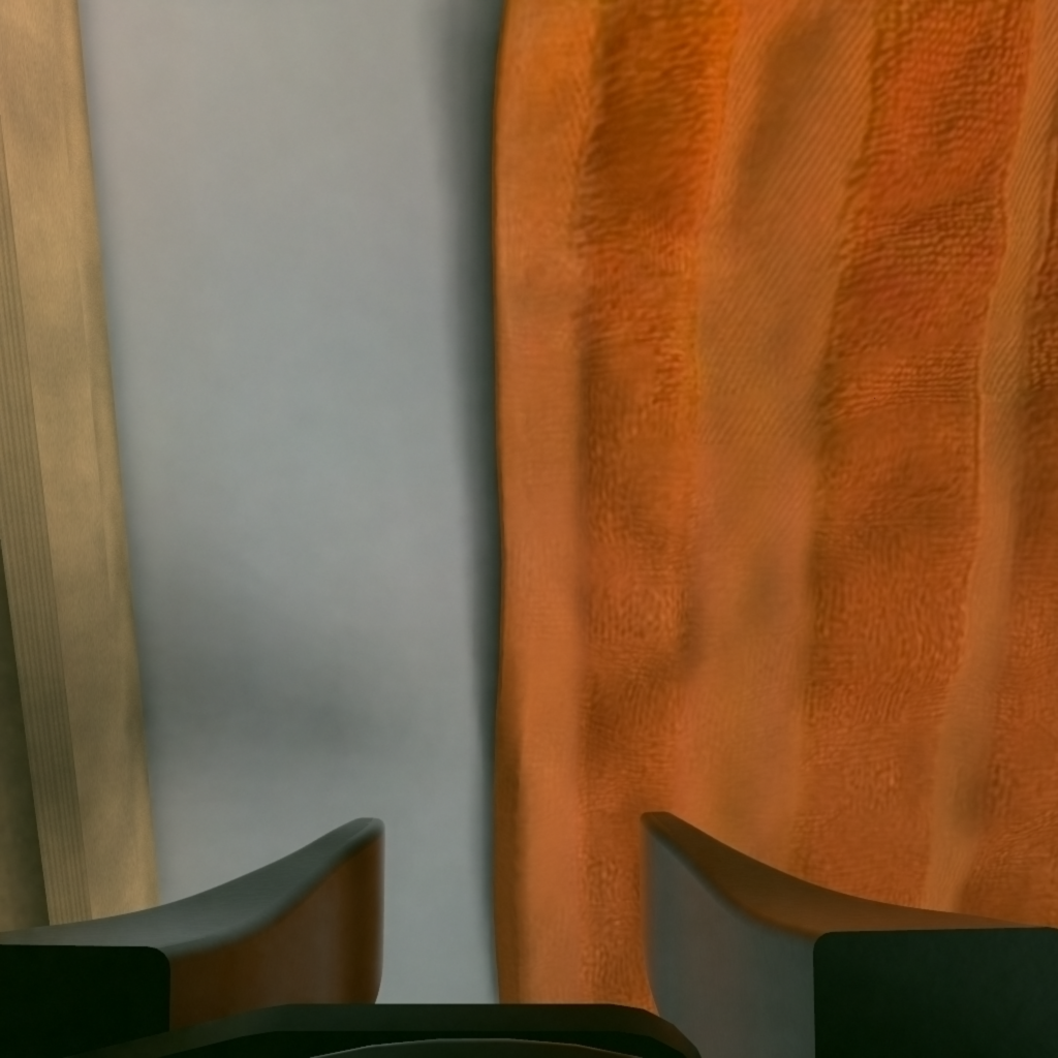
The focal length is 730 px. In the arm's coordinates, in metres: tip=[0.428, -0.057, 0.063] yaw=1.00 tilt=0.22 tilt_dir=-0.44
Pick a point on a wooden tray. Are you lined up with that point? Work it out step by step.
Wooden tray: at (115, 522)
Spot straight below the gripper: (511, 763)
Error right in the picture: about -0.078 m
Error up in the picture: about 0.052 m
Picture right, in the arm's axes = (cos(yaw), sin(yaw)) = (cos(1.00), sin(1.00)) = (0.540, 0.841)
Picture up, in the arm's axes = (-sin(yaw), cos(yaw)) = (-0.841, 0.540)
Move = error right * picture right + error up * picture up = -0.078 * (0.540, 0.841) + 0.052 * (-0.841, 0.540) = (-0.086, -0.038) m
New position = tip + move = (0.428, -0.057) + (-0.086, -0.038) = (0.342, -0.095) m
Length of the move = sqrt((-0.086)^2 + (-0.038)^2) = 0.094 m
Lined up (within 0.02 m)? 0.094 >= 0.02, so no
